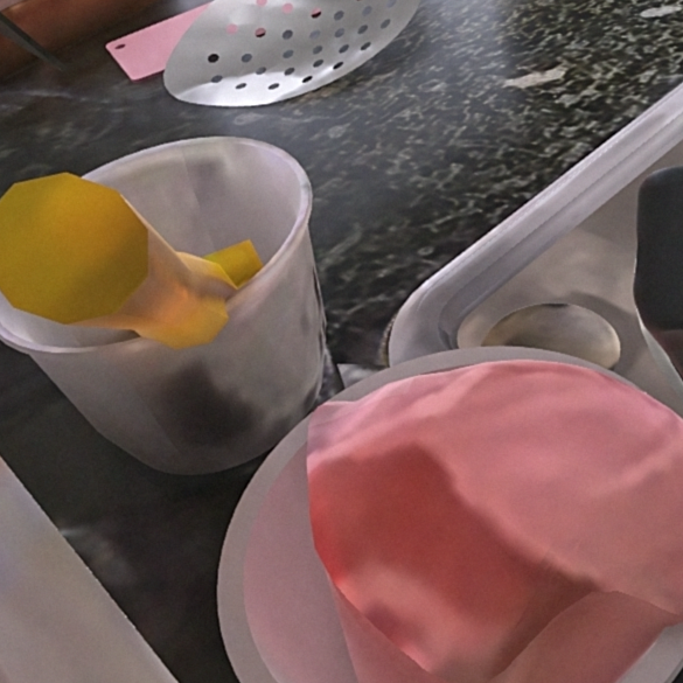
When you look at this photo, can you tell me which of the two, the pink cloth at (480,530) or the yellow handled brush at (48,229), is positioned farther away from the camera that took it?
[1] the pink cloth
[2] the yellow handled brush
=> [1]
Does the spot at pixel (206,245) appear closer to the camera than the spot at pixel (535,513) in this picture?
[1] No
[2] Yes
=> [1]
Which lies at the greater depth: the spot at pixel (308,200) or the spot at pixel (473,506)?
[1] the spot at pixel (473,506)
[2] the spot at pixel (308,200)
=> [2]
